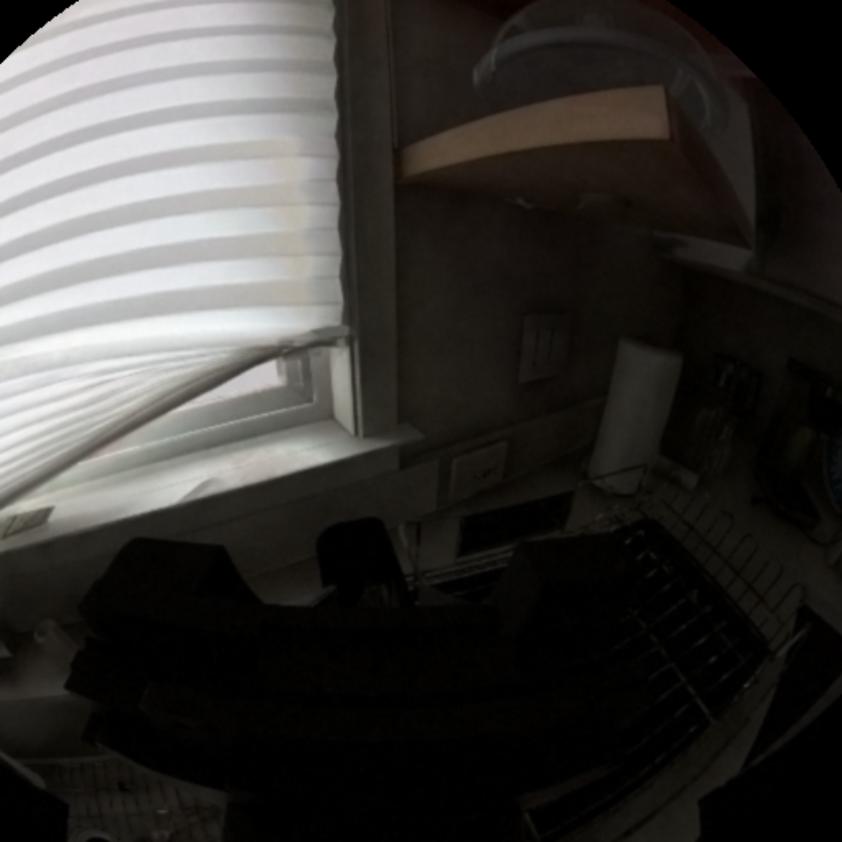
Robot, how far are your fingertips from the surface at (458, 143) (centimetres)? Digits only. 35.7
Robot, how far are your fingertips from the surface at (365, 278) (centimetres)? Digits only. 33.7
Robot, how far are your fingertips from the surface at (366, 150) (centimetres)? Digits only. 41.4
